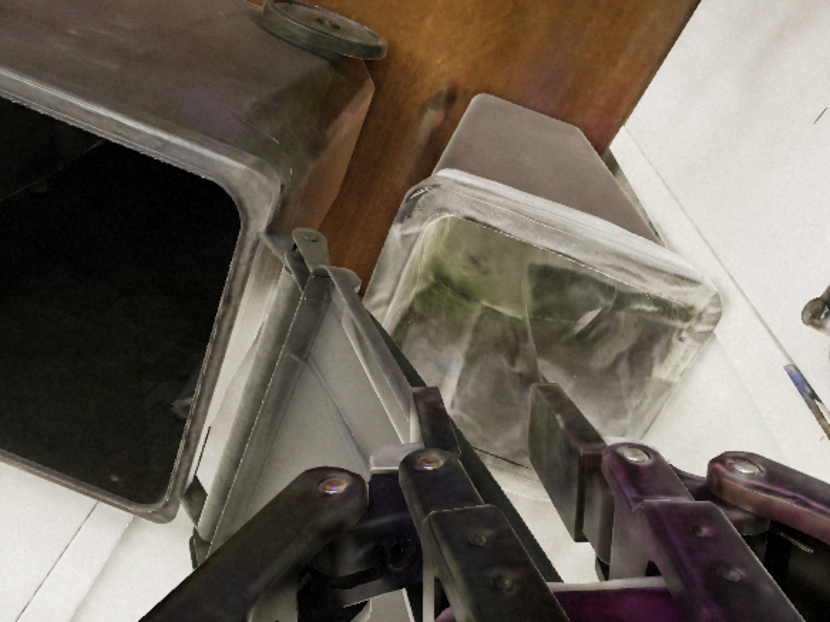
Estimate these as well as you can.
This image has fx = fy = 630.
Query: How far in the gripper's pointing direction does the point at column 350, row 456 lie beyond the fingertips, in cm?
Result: 27.3
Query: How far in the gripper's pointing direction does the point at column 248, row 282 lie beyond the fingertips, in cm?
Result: 42.2
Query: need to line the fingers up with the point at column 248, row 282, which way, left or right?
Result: left
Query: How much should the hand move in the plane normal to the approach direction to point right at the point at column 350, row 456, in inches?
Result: left by 1.5 and down by 6.1
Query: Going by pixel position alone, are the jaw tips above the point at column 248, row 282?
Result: no
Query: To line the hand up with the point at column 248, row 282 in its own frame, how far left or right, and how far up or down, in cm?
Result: left by 13.1 and down by 5.9
